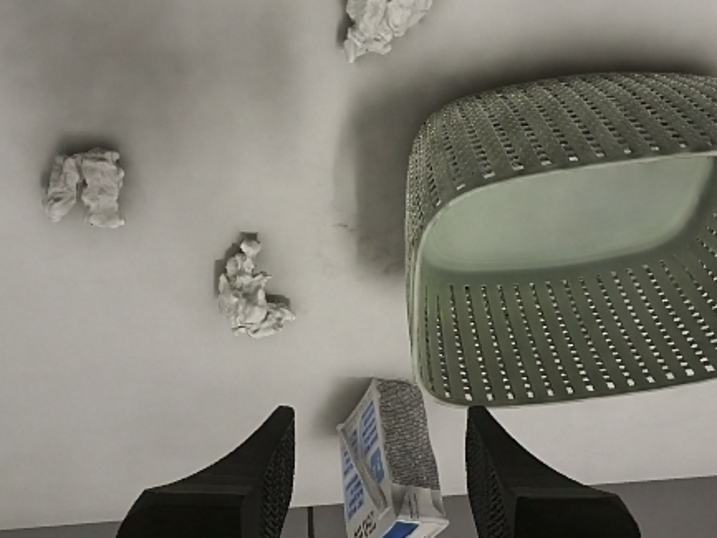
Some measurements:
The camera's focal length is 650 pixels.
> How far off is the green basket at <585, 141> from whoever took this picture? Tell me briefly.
About 262 millimetres.
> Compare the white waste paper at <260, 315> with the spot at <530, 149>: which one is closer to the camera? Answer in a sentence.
The spot at <530, 149> is closest.
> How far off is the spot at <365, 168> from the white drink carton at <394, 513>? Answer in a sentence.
I'd say 206 millimetres.
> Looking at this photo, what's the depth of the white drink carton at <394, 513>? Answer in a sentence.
Its depth is about 394 millimetres.
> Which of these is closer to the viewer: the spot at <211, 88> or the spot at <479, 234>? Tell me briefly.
The spot at <211, 88>.
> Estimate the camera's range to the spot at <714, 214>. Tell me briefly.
403 millimetres.
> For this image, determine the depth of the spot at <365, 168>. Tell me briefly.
Approximately 355 millimetres.
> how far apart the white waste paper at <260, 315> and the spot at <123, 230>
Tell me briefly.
Close to 89 millimetres.
